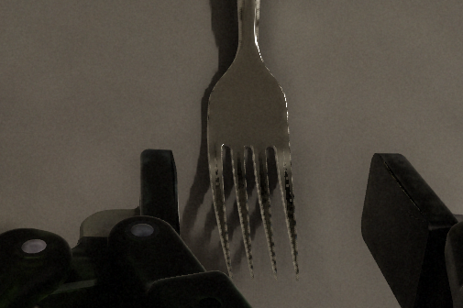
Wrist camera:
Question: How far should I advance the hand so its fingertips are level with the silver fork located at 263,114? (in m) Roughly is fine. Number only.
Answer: 0.05

